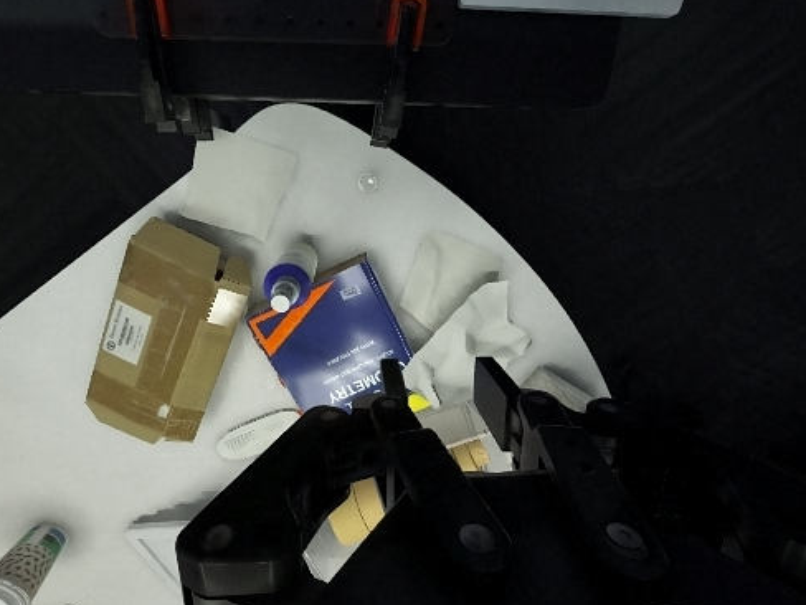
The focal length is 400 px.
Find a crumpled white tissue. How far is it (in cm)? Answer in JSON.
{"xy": [488, 326], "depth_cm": 58.9}
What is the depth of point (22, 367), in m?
0.588
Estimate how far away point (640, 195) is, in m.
1.270
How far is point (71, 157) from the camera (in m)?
1.151
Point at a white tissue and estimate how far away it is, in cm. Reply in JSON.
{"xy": [240, 171], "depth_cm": 51.1}
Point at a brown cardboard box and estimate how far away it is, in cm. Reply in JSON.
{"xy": [185, 323], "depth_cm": 50.9}
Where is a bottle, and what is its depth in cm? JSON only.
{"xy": [284, 281], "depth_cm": 40.1}
